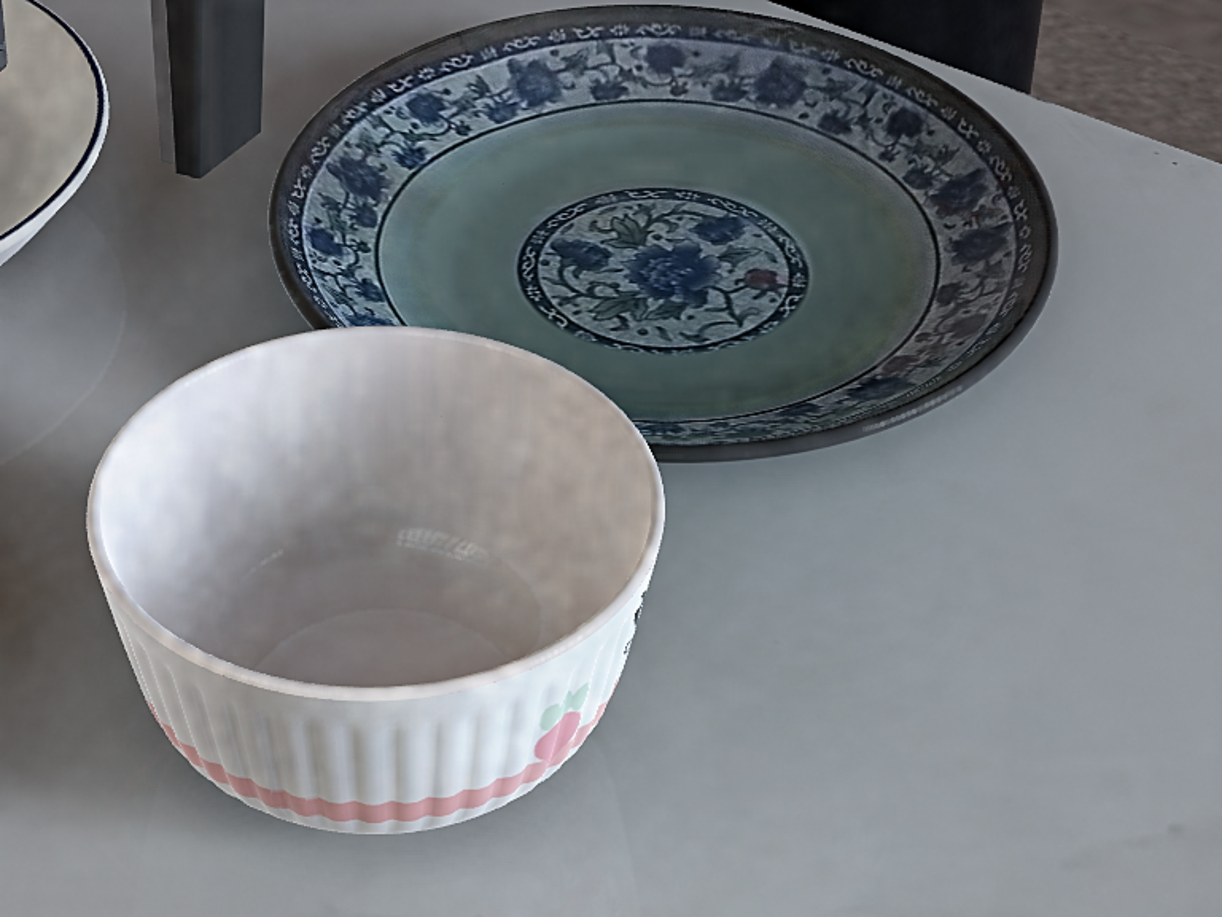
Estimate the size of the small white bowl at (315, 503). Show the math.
True size ≈ 11.2 cm
Edges: (129, 659), (661, 482)
Size in pixels = sqrt((661 - 129)^2 + (659 - 482)^2) = 561 px
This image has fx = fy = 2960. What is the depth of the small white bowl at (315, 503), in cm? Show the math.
Depth = focal length * true size / size in pixels = 2960 * 11.2 / 561 = 59.1 cm
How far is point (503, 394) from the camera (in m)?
0.632
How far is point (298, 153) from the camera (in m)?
0.755
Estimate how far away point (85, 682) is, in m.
0.636
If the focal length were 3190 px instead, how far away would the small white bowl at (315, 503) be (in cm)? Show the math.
Depth = focal length * true size / size in pixels = 3190 * 11.2 / 561 = 63.7 cm
